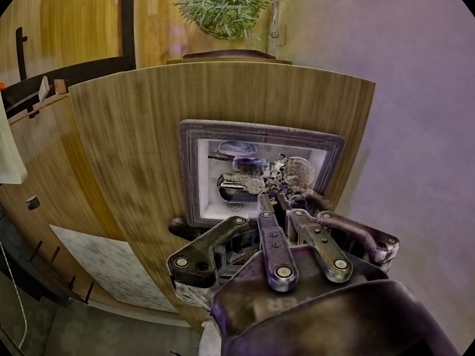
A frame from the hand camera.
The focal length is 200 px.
In tool coordinates, the vertical delta from the gripper's pointing axis to the small oval disc seen at [249, 149] is 1.8 inches up.
Seen from the wrist camera, the small oval disc seen at [249, 149] is offset from the fingertips by 0.7 inches left.
The axial distance from the jaws to the small oval disc seen at [249, 149] is 0.8 inches.
